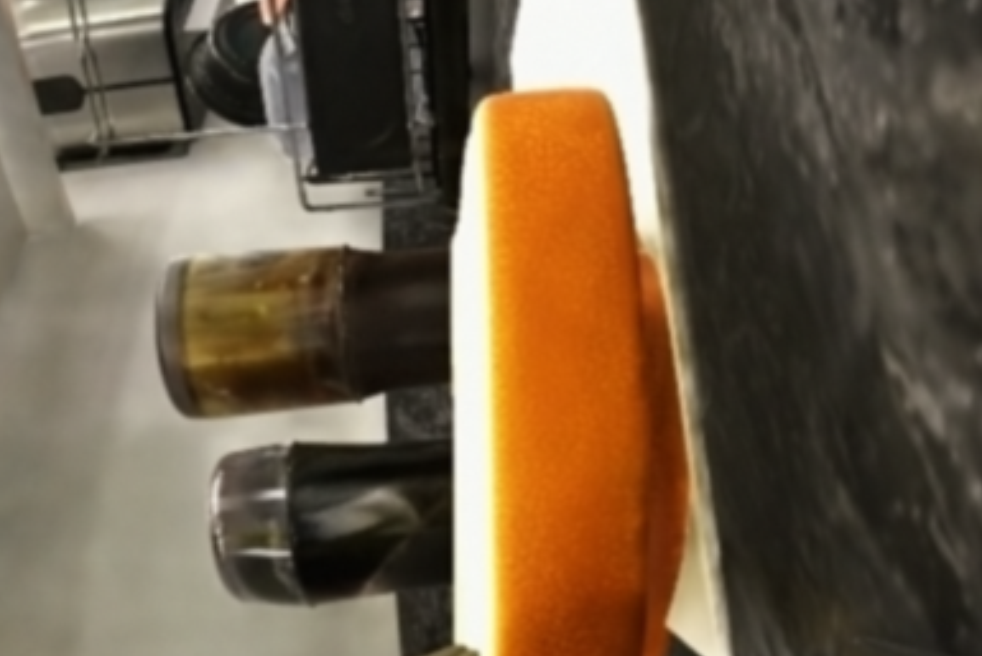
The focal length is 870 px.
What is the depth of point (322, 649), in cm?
50.0
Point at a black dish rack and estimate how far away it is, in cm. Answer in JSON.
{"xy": [330, 31], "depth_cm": 62.1}
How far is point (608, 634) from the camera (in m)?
0.097
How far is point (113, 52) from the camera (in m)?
0.803
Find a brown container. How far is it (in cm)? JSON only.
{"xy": [368, 328], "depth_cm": 42.9}
